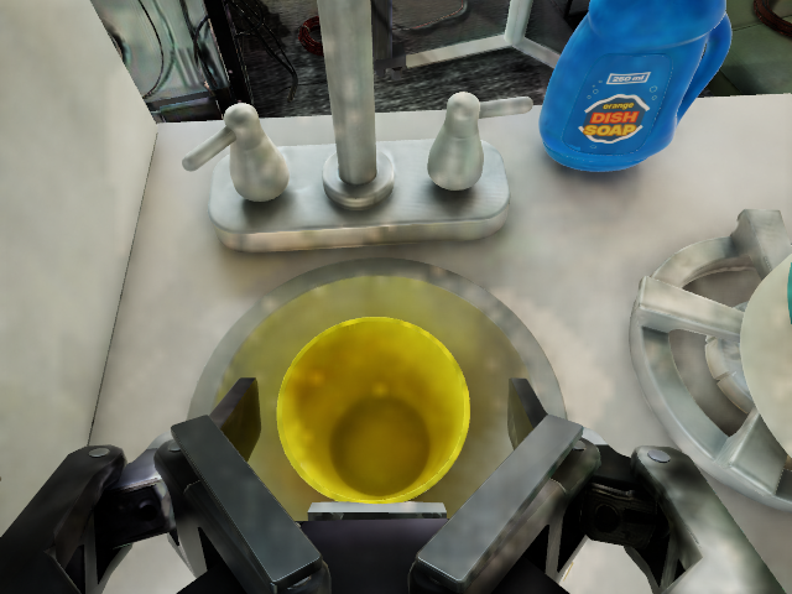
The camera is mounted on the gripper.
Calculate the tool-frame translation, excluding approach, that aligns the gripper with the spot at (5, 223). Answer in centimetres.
To line the gripper up with the spot at (5, 223) in its own frame, it should move 13.2 cm left and 5.9 cm up.

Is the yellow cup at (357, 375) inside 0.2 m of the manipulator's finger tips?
Yep.

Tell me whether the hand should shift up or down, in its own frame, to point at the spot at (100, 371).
In gripper coordinates, pointing straight at the spot at (100, 371) requires the gripper to move down.

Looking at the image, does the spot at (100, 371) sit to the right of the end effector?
Nope.

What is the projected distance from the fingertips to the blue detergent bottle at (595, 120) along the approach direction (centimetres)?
10.0 cm along the approach axis.

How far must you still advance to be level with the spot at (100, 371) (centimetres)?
Around 4.2 cm to go.

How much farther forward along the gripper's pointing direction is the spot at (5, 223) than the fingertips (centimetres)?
0.8 cm ahead.

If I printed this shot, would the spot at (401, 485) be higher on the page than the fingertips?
Nope.

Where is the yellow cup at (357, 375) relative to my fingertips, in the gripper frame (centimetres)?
The hand-frame displacement from the fingertips to the yellow cup at (357, 375) is 1.5 cm left, 2.8 cm down and 6.6 cm forward.

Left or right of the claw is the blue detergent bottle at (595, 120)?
right

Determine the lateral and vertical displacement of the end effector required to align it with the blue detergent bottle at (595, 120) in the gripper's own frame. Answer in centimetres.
The gripper should go 10.4 cm right and 9.5 cm up.

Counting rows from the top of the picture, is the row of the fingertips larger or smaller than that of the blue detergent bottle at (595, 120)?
The row number is larger for the fingertips.

